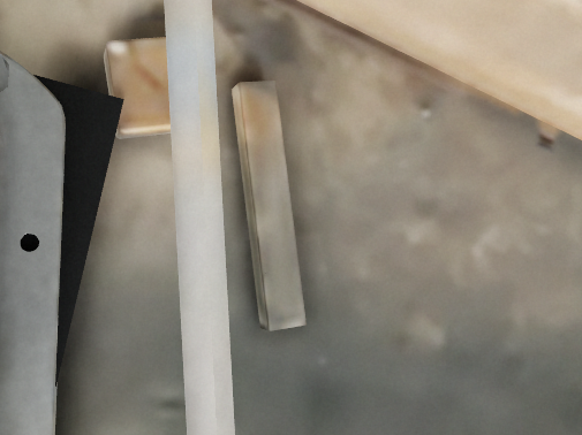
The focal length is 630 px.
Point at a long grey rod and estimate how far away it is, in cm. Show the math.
Pixel: (203, 304)
Opposite edges: (176, 242), (224, 240)
Size in the image = √((224 − 176)² + (242 − 240)²) = 48 px
Physical size ≈ 1.1 cm
Depth = focal length × physical size ÷ size in the image = 630 × 1.1 ÷ 48 = 14.4 cm
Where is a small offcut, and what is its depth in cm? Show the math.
Pixel: (279, 254)
Opposite edges: (252, 81), (283, 329)
Size in the image = √((283 − 252)² + (329 − 81)²) = 250 px
Physical size ≈ 9.4 cm
Depth = focal length × physical size ÷ size in the image = 630 × 9.4 ÷ 250 = 23.7 cm
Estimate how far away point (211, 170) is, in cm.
14.3
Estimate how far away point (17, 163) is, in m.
0.20
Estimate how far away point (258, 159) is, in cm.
23.6
